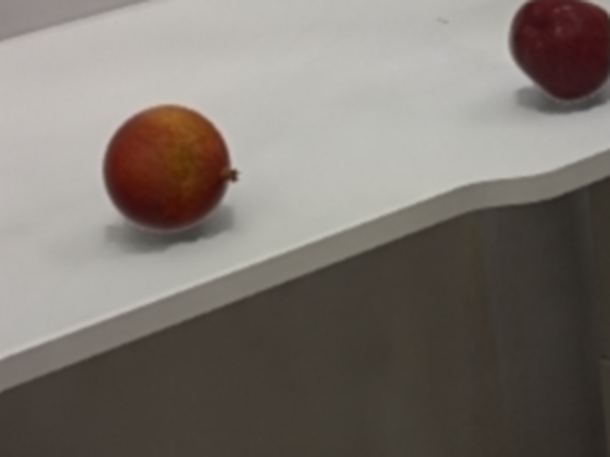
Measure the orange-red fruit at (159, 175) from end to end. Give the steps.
Actual span ≈ 7.2 cm
Edges: (120, 215), (213, 123)
Span in pixels = √((213 − 120)² + (215 − 123)²) = 131 px
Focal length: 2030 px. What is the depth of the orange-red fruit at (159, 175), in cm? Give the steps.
Depth = focal length × actual span ÷ span in pixels = 2030 × 7.2 ÷ 131 = 111.6 cm
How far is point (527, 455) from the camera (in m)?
2.05
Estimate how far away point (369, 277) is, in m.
1.89
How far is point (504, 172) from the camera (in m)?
1.20
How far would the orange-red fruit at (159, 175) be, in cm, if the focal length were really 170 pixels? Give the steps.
Depth = focal length × actual span ÷ span in pixels = 170 × 7.2 ÷ 131 = 9.3 cm
